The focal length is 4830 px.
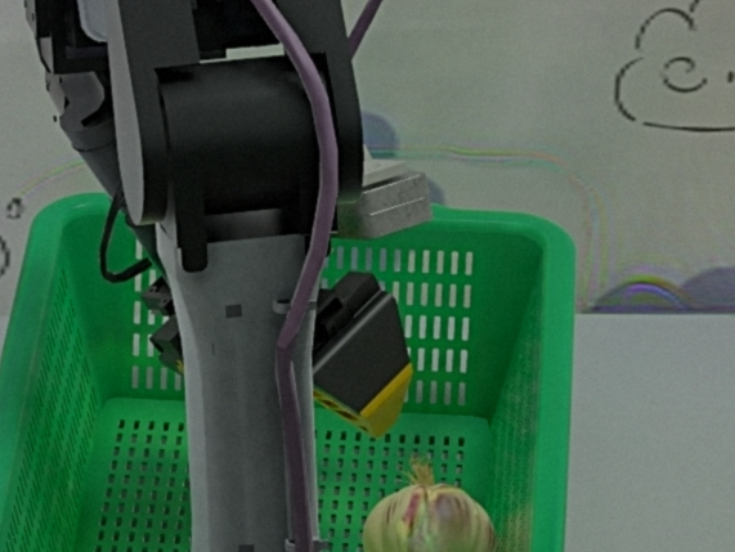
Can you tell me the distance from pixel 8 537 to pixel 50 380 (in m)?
0.151

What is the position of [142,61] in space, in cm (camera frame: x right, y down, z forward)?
(-9.0, -8.6, 192.4)

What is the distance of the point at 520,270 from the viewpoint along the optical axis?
2413 millimetres

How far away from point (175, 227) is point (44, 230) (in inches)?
18.68

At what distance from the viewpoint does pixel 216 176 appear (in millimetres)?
1924

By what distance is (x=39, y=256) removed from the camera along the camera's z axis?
7.785ft

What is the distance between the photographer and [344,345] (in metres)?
2.199

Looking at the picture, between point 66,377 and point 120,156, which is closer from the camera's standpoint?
point 120,156

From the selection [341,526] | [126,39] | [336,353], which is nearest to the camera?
[126,39]

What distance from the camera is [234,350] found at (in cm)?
195.1

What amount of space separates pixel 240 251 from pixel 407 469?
1.592 feet

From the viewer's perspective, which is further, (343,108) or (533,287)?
(533,287)

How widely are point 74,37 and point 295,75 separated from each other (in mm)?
241

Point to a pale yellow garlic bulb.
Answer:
(447, 525)

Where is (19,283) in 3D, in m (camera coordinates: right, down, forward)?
(-0.169, 0.004, 2.354)

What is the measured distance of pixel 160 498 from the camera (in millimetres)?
2381

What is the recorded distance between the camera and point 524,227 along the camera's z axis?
240.6cm

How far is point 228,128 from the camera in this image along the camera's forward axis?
192.1 centimetres
